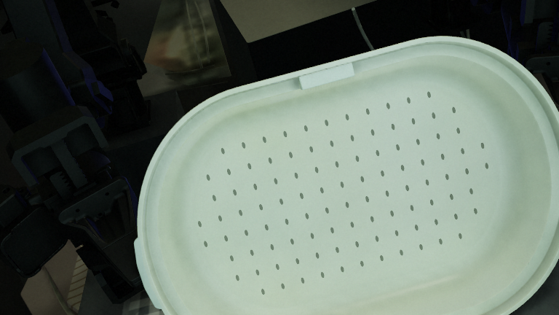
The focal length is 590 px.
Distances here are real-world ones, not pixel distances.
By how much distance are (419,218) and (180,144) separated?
0.654 feet

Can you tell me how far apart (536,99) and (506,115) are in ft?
0.109

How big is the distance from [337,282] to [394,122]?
5.32 inches

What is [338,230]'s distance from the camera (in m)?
0.468

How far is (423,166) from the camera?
0.465 metres

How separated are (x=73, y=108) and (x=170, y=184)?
87 millimetres

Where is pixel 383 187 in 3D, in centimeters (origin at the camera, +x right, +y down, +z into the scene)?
(8.2, 2.4, 46.6)

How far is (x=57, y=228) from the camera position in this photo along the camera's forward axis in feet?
1.569

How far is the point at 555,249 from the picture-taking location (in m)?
0.433

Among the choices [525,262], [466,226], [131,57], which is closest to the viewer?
[525,262]

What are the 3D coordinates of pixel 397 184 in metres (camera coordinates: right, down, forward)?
(0.093, 0.021, 0.466)

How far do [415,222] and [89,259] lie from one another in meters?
0.260

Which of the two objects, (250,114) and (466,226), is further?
(466,226)

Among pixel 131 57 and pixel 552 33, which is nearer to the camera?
pixel 552 33

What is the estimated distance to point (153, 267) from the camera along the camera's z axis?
42.1 cm

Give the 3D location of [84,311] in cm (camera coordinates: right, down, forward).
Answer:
(-18.4, 14.6, 56.0)

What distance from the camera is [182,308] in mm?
428

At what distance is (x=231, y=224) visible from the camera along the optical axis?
18.17 inches

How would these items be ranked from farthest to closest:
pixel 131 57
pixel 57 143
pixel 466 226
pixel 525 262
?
pixel 131 57 > pixel 466 226 > pixel 525 262 > pixel 57 143

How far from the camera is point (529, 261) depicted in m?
0.442

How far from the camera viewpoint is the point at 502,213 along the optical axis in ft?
1.556

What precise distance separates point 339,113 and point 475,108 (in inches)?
4.22
